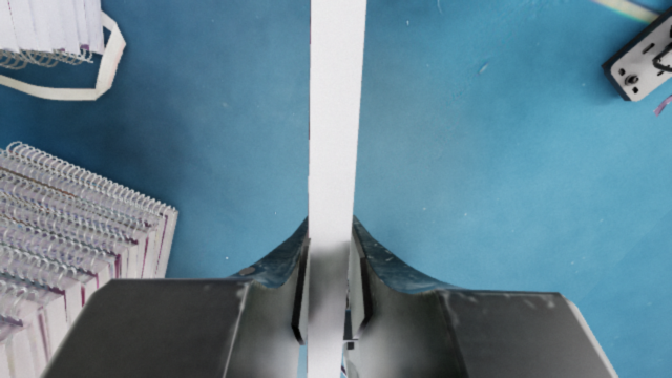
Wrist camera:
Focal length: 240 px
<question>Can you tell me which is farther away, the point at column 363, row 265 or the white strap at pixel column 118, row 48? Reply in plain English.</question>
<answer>I'd go with the white strap at pixel column 118, row 48.</answer>
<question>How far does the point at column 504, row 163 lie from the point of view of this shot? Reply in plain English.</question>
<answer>It's 0.400 meters away.</answer>
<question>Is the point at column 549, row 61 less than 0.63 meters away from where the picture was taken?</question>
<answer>yes</answer>
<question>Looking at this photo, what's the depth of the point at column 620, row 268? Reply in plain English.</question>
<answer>Looks like 0.453 meters.</answer>
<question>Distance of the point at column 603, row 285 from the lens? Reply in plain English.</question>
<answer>Roughly 0.469 meters.</answer>
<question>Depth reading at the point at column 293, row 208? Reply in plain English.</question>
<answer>Its depth is about 0.460 meters.</answer>
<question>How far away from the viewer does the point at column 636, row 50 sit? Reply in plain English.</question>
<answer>0.314 meters from the camera.</answer>
